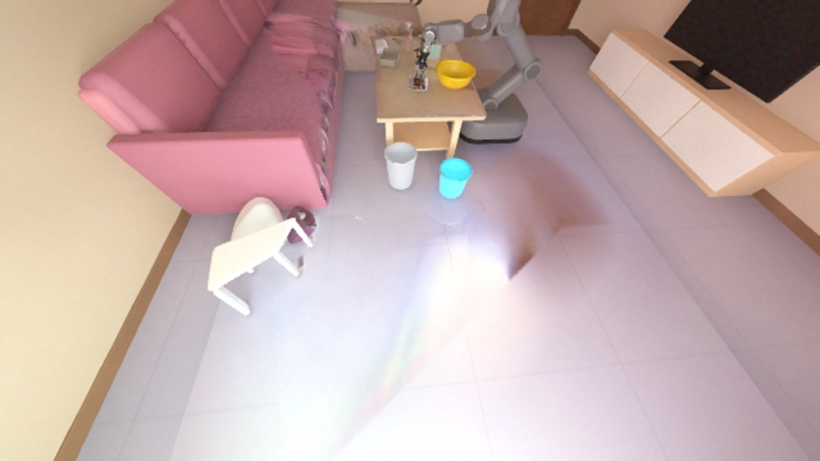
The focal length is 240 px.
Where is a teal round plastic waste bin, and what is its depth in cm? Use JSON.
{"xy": [455, 174], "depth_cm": 192.4}
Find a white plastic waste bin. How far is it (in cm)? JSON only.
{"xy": [397, 164], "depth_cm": 166.9}
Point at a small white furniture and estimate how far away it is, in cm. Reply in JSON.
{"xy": [250, 250], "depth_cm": 123.6}
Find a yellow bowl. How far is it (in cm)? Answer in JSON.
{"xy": [458, 68], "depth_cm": 186.2}
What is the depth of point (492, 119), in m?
2.032
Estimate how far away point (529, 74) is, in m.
1.893
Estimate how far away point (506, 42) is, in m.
1.724
